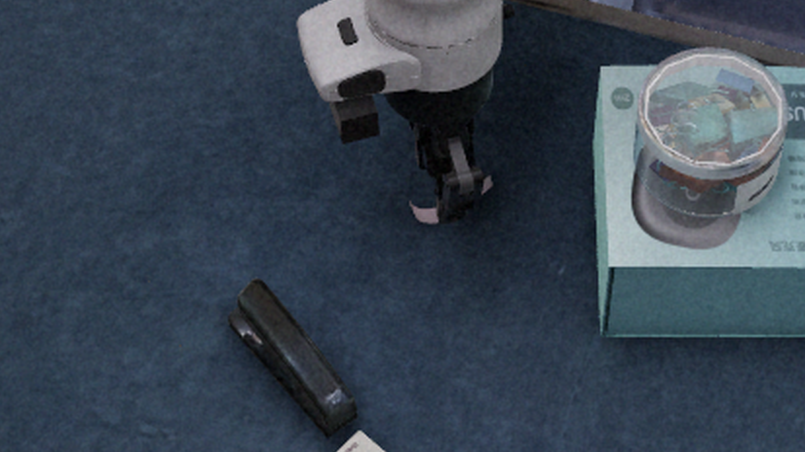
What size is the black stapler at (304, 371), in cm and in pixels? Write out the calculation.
Physical size ≈ 11.9 cm
Endpoints: (238, 294), (348, 423)
Size in the image = √((348 - 238)² + (423 - 294)²) = 170 px
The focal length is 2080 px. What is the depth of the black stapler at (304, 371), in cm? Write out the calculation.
Depth = focal length · physical size / size in the image = 2080 · 11.9 / 170 = 145.6 cm
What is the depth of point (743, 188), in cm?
142.7
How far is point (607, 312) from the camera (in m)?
1.509
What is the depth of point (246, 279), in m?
1.527
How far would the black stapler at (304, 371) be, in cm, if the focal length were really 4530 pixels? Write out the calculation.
Depth = focal length · physical size / size in the image = 4530 · 11.9 / 170 = 317.1 cm
